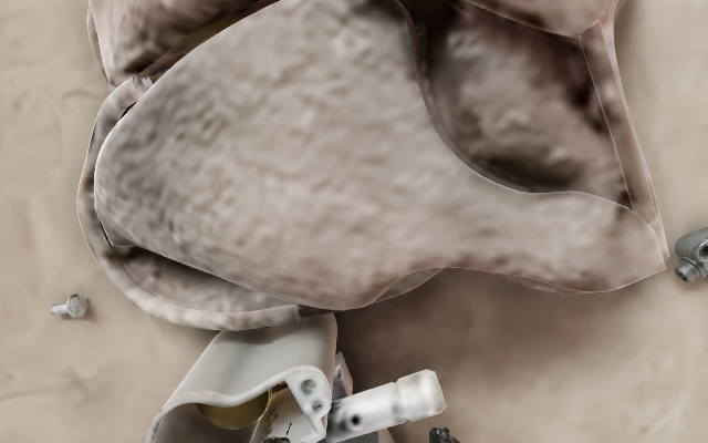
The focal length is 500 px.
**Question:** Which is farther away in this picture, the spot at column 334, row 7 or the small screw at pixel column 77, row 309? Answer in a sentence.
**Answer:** The small screw at pixel column 77, row 309 is deeper.

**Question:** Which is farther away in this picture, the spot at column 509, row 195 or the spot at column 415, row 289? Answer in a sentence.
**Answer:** The spot at column 415, row 289 is deeper.

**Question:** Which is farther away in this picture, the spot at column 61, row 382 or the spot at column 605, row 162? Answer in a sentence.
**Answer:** The spot at column 61, row 382 is deeper.

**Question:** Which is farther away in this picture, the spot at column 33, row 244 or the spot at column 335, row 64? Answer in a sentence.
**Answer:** The spot at column 33, row 244 is deeper.

